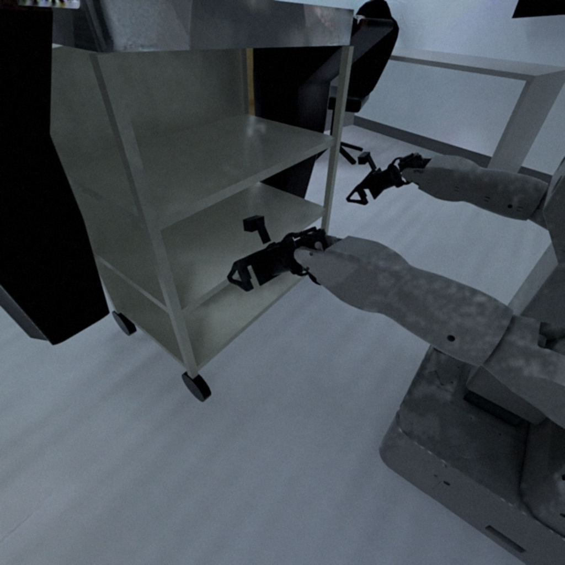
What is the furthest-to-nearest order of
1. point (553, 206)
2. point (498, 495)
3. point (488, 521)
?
point (488, 521), point (498, 495), point (553, 206)

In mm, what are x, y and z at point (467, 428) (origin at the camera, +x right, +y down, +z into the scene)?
(449, 354, 773)

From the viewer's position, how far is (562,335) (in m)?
0.431

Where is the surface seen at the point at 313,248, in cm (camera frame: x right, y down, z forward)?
(5.5, -6.1, 56.7)

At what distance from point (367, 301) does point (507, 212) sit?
55.2 cm

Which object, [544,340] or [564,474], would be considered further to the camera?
[564,474]

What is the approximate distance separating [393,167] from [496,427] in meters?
0.751

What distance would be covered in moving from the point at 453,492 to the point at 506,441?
174 mm

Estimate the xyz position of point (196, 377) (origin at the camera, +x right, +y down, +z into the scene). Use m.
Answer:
(-0.272, 0.302, 1.011)

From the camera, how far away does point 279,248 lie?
62.6cm

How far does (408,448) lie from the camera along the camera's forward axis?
0.773 meters

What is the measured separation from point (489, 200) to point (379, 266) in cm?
52.2

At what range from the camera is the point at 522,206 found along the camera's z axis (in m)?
0.768

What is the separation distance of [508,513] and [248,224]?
2.680 feet

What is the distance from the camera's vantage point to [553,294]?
0.547m

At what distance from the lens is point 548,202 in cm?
49.2

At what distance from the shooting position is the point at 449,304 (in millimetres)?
444

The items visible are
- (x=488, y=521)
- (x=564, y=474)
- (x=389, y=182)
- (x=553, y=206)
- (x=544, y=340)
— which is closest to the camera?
(x=544, y=340)

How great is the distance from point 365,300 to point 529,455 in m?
0.580

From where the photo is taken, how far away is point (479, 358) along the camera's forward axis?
0.436m

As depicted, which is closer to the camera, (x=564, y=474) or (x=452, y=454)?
(x=564, y=474)

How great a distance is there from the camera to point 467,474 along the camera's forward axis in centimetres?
69.7

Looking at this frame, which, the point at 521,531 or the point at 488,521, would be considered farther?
the point at 488,521
